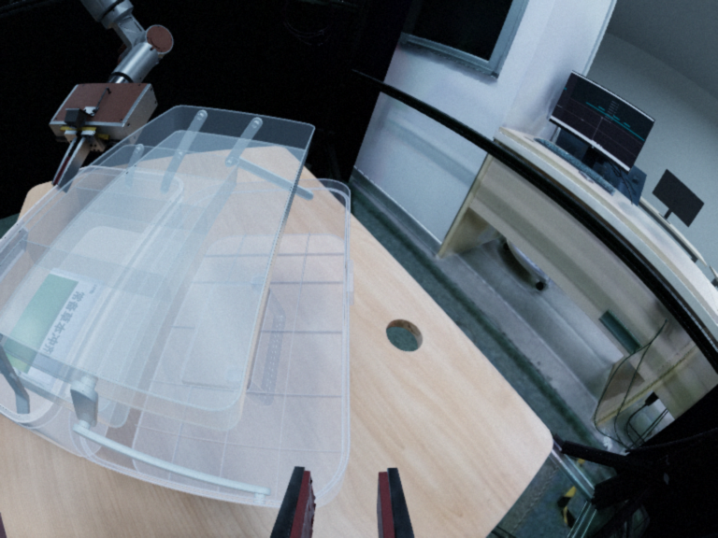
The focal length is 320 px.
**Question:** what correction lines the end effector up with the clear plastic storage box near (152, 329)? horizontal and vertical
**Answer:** 91 millimetres to the left and 46 millimetres up to line up with the clear plastic storage box near (152, 329).

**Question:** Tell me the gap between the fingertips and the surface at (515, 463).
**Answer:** It measures 306 millimetres.

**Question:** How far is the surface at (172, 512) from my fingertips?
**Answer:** About 210 millimetres straight-line.

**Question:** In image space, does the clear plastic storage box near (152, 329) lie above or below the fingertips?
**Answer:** In the 2D image, the clear plastic storage box near (152, 329) is above the fingertips.

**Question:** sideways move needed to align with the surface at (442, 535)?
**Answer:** Probably 83 millimetres to the right.

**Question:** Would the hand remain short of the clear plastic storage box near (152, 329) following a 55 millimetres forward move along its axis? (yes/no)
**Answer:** No

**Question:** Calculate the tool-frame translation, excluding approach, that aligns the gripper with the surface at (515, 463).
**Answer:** In the gripper's own frame, pointing the fingers straight at the surface at (515, 463) calls for a shift of 185 millimetres to the right and 170 millimetres down.

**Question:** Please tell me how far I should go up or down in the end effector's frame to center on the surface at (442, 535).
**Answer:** Approximately 186 millimetres down.

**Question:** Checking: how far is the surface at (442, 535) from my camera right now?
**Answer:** Depth: 217 millimetres.

